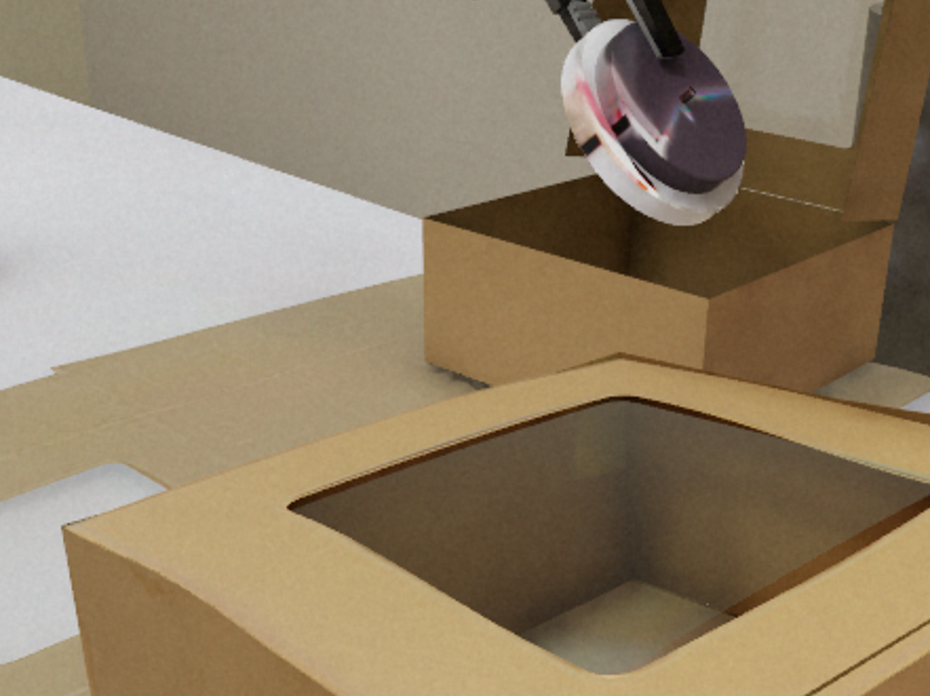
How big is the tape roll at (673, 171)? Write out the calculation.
True size ≈ 9.1 cm
Edge pixels: (579, 42), (733, 197)
Size in the image = √((733 − 579)² + (197 − 42)²) = 218 px
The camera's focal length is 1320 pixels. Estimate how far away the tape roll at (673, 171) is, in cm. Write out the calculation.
Distance = focal length × true size ÷ size in the image = 1320 × 9.1 ÷ 218 = 55.1 cm
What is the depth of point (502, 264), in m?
0.570
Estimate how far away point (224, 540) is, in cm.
25.2
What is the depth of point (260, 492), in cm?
27.4
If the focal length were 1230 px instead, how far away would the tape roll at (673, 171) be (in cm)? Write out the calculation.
Distance = focal length × true size ÷ size in the image = 1230 × 9.1 ÷ 218 = 51.3 cm
